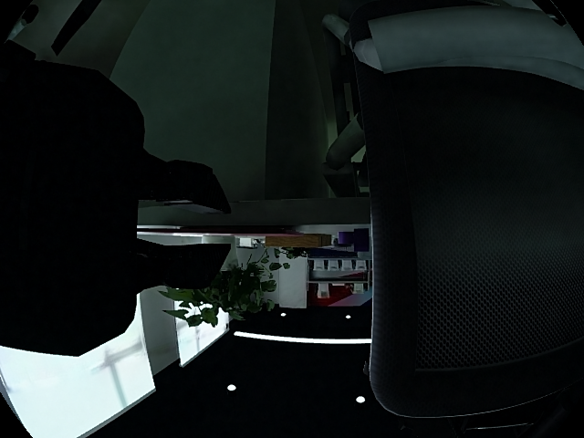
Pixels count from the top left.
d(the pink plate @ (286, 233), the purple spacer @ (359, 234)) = 4.2 inches
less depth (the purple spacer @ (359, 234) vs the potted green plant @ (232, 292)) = the purple spacer
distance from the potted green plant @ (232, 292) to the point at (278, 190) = 22.5 inches
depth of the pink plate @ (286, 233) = 7.5 inches
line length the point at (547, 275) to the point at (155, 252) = 11.7 inches
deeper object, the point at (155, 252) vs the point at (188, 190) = the point at (188, 190)
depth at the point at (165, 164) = 4.3 inches
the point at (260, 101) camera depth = 9.7 inches
